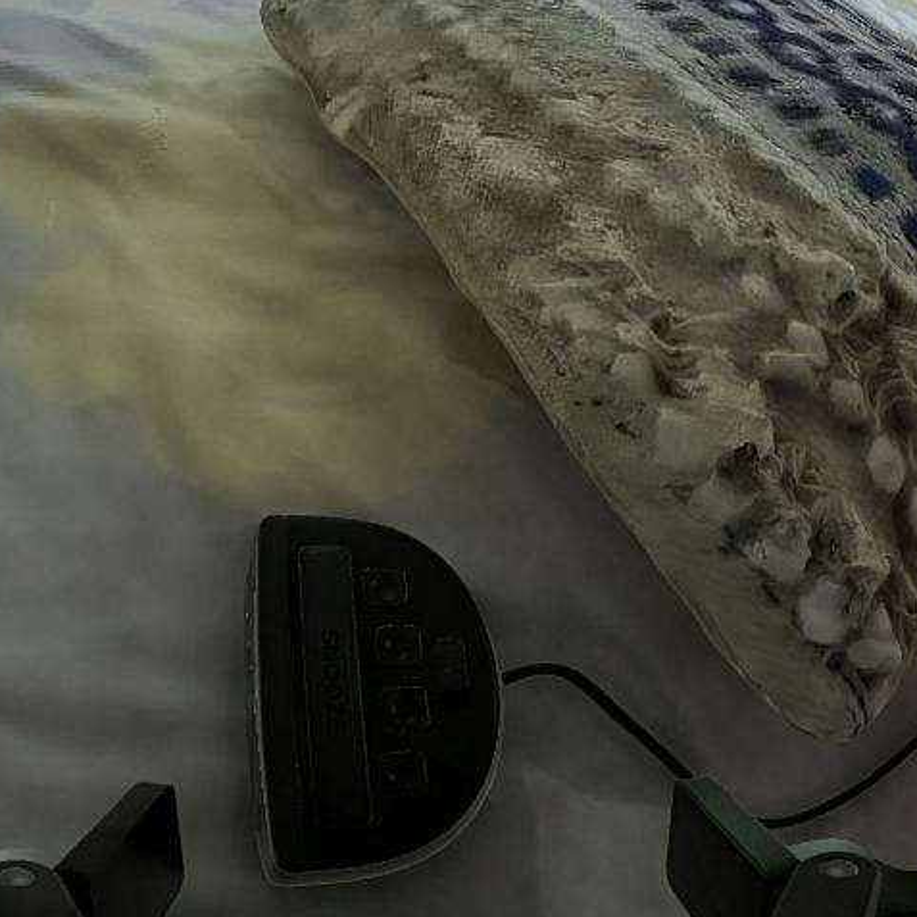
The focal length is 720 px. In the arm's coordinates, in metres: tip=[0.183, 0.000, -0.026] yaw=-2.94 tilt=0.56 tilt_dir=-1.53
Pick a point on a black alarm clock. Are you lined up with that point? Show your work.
Black alarm clock: at (400, 650)
Going straight down, the gripper lands at: (407, 826)
Offset right in the image ~ -0.003 m
Offset up in the image ~ 0.042 m
Image right, in the arm's axes = (cos(yaw), sin(yaw)) = (cos(-2.94), sin(-2.94)) = (-0.980, -0.200)
Image up, in the arm's axes = (-sin(yaw), cos(yaw)) = (0.200, -0.980)
Move = offset right * image right + offset up * image up = -0.003 * (-0.980, -0.200) + 0.042 * (0.200, -0.980) = (0.011, -0.041) m
Target = tip + move = (0.183, 0.000) + (0.011, -0.041) = (0.194, -0.041) m
Distance to move = sqrt(0.011**2 + (-0.041)**2) = 0.042 m
Lined up (within 0.02 m)? 0.042 >= 0.02, so no
